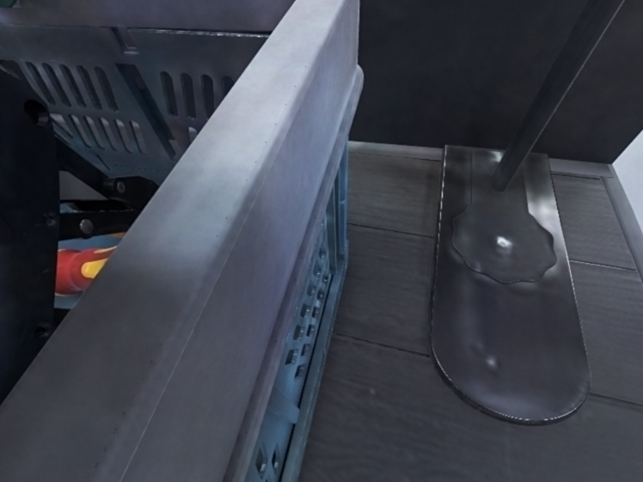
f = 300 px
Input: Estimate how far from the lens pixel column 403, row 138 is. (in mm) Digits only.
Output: 258
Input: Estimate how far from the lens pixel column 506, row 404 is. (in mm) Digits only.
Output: 143
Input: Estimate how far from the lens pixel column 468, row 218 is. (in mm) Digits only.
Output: 205
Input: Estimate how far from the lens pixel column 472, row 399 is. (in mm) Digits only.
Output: 145
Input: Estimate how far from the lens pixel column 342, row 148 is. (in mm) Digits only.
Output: 79
